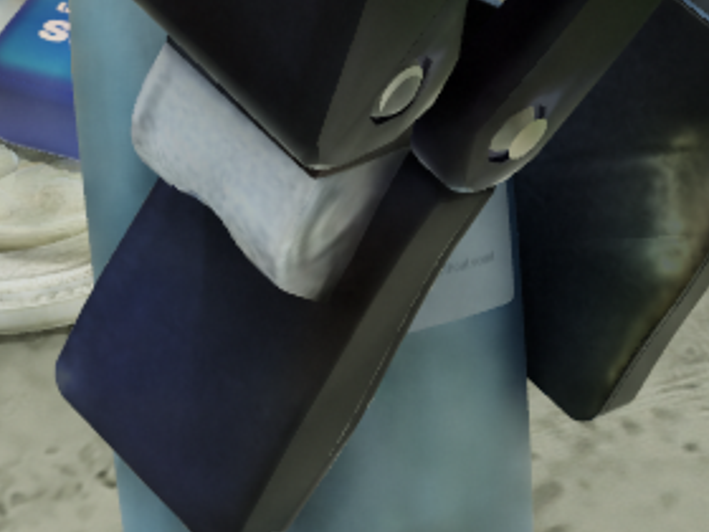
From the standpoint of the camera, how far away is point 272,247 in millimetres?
198

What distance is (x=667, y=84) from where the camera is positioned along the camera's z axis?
24.9 centimetres

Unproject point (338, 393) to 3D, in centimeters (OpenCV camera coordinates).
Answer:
(-0.1, 0.9, 21.4)

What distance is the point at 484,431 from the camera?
0.249 meters

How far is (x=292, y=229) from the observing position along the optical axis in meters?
0.197

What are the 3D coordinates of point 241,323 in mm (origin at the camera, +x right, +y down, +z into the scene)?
(-8, 4, 216)

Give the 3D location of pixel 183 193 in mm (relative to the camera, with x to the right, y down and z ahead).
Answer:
(-13, -5, 217)

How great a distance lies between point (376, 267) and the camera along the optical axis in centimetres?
20.7

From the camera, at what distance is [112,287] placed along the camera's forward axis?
223 millimetres

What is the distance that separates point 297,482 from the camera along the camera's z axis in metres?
0.219

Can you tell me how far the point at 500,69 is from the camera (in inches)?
7.55

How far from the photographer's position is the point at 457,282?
9.63 inches
